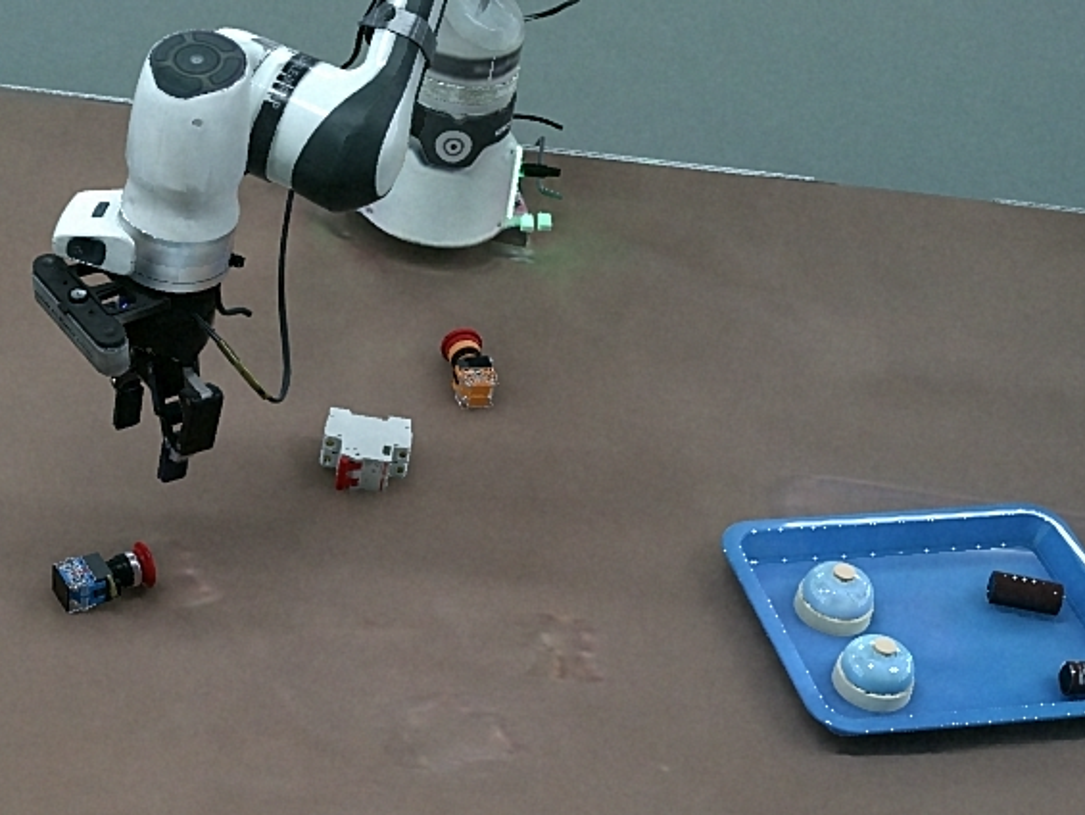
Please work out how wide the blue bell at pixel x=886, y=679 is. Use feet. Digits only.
0.2
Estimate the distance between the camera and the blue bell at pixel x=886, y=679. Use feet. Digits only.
7.4
